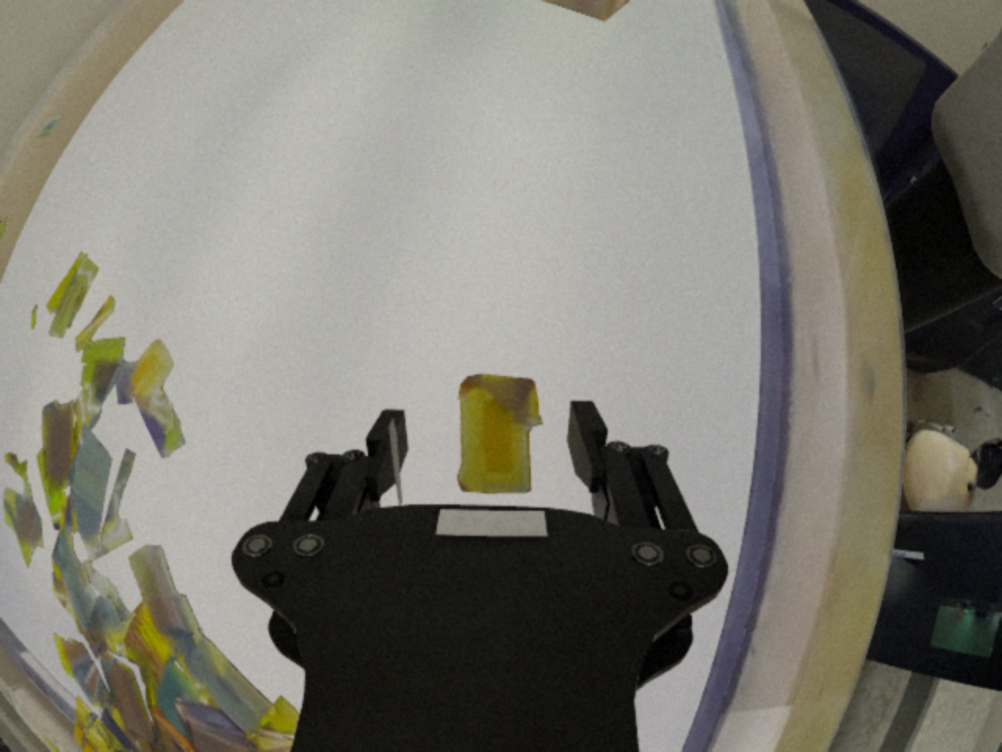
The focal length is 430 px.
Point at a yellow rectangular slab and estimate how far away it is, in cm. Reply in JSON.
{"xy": [498, 441], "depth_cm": 15.1}
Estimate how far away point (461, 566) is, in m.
0.067
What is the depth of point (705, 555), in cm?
6.7
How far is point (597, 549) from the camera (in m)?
0.071
